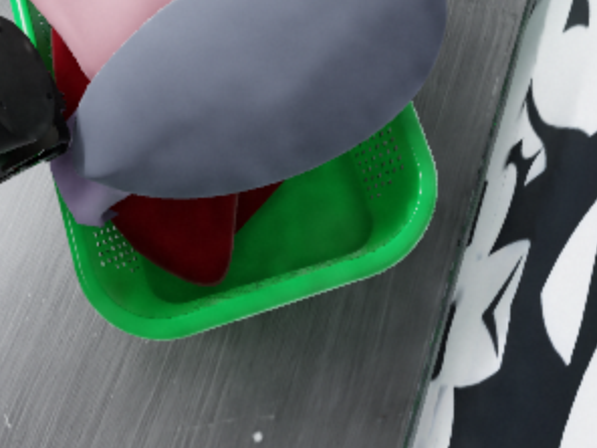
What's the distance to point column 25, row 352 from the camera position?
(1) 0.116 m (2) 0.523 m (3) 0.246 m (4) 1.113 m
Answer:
(2) 0.523 m
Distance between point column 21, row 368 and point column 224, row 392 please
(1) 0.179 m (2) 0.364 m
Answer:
(1) 0.179 m
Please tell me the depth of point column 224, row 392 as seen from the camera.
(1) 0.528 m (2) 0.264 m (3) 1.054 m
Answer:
(1) 0.528 m
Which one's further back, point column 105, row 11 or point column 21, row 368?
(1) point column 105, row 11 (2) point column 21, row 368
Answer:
(2) point column 21, row 368
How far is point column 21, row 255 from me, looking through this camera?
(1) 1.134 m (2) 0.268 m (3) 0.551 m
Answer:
(3) 0.551 m
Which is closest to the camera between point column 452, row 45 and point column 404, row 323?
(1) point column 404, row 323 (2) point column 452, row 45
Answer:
(1) point column 404, row 323
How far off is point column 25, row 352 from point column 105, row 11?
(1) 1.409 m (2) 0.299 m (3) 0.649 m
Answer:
(2) 0.299 m
